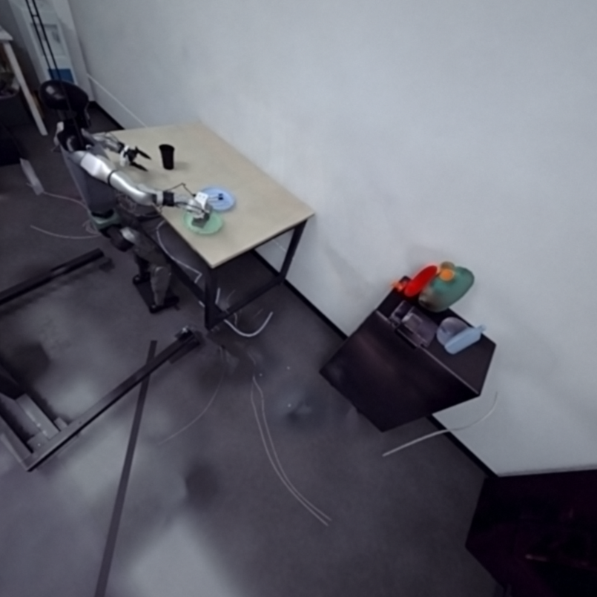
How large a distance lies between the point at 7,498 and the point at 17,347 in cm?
74.6

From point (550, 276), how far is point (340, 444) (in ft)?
4.554

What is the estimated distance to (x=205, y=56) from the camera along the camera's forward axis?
1.661 metres

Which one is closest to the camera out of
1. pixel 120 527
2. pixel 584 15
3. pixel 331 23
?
pixel 584 15

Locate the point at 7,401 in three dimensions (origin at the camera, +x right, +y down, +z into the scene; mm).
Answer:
(-1479, 517, 1413)

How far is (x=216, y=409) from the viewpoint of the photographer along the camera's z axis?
5.441 feet

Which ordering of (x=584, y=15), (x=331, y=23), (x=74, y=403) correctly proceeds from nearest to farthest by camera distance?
(x=584, y=15) < (x=331, y=23) < (x=74, y=403)

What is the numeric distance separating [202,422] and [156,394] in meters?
0.315

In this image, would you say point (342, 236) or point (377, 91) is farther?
point (342, 236)

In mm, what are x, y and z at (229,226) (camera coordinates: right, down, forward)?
(-363, -385, 1437)

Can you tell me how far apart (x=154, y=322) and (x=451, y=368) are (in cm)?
174.7

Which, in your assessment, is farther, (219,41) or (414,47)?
(219,41)

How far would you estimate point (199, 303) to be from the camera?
2015 mm

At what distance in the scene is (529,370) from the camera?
135.2 cm

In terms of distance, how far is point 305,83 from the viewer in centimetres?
133.9

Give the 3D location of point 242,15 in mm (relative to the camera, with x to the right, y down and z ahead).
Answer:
(-292, -1473, 1372)

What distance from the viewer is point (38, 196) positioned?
2.149m

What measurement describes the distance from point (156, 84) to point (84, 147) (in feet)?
5.279

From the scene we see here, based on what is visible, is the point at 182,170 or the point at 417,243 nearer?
the point at 417,243

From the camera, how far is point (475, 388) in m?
1.195

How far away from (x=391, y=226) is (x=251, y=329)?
3.858 ft

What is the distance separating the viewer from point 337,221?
1.646 meters

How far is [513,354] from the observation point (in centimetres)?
136.0
